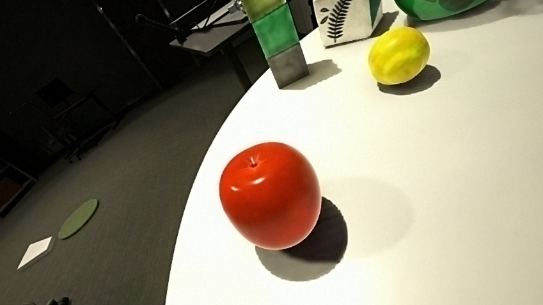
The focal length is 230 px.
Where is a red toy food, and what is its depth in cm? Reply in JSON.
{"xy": [283, 178], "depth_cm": 13.9}
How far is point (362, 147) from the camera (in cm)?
21.6
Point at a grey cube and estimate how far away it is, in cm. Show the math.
Location: (283, 70)
Edges: (272, 74), (304, 57)
Size in pixels = sqrt((304 - 272)^2 + (74 - 57)^2) = 36 px
Physical size ≈ 5.4 cm
Depth = focal length * physical size / size in pixels = 230 * 5.4 / 36 = 34.5 cm
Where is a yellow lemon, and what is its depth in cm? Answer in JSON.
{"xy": [400, 43], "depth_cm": 21.8}
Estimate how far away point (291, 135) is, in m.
0.280
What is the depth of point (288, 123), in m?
0.302
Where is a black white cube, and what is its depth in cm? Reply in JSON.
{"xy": [343, 18], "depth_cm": 35.5}
